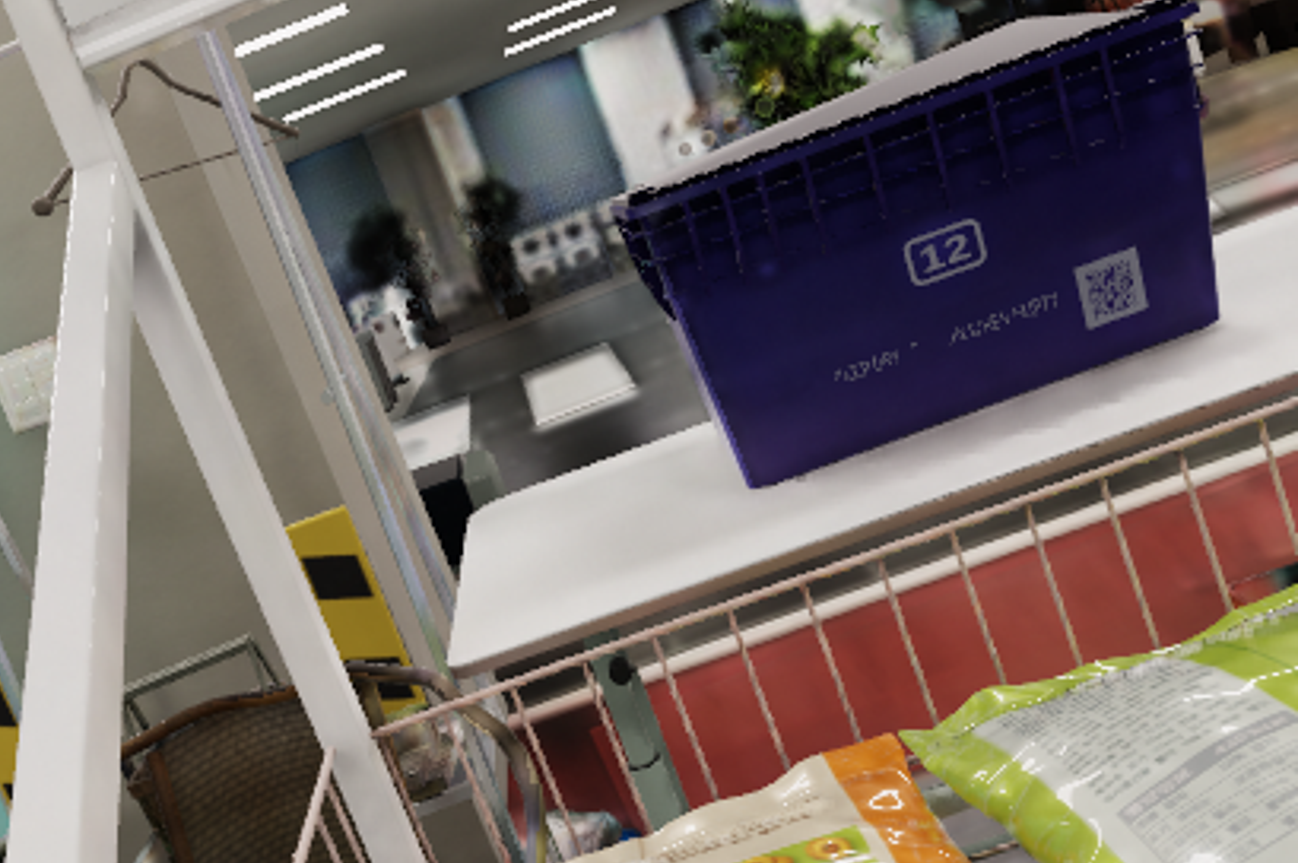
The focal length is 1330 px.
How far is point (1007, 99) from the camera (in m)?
1.239
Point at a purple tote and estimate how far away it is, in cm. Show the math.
Position in the image: (785, 239)
Endpoints: (676, 333), (1202, 141)
Size in pixels = sqrt((1202 - 676)^2 + (333 - 141)^2) = 560 px
Real size: about 51.8 cm
Depth = focal length * real size / size in pixels = 1330 * 51.8 / 560 = 123.0 cm
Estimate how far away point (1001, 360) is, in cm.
130.1
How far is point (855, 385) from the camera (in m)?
1.310
